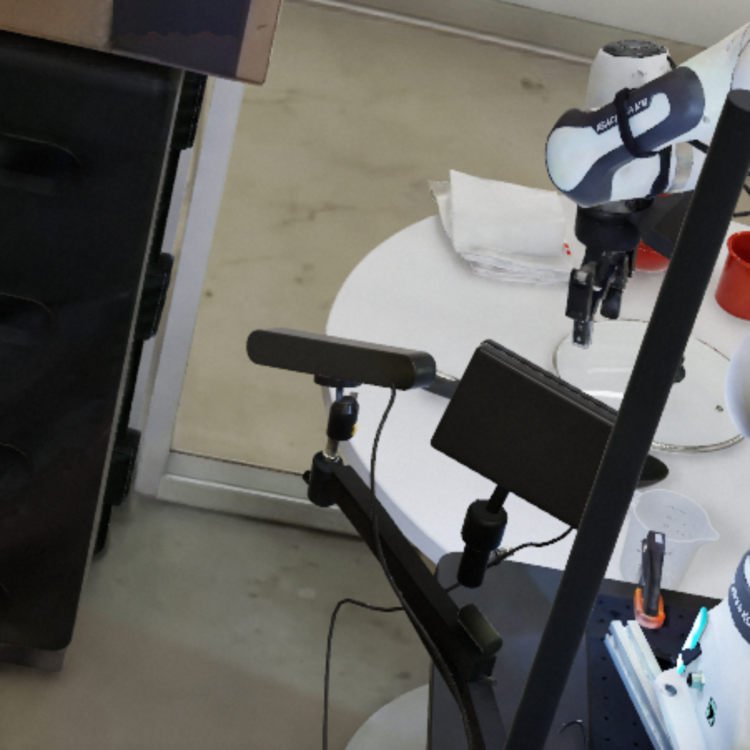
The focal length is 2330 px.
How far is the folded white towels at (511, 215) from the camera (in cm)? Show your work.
Physical span: about 14.3 cm
Edge pixels: (450, 206), (565, 224)
Apparent span = sqrt((565 - 450)^2 + (224 - 206)^2) = 116 px
Depth = focal length * physical span / apparent span = 2330 * 14.3 / 116 = 287.2 cm
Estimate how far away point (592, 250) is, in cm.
252.3
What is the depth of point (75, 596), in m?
3.029
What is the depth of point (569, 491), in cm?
182.3
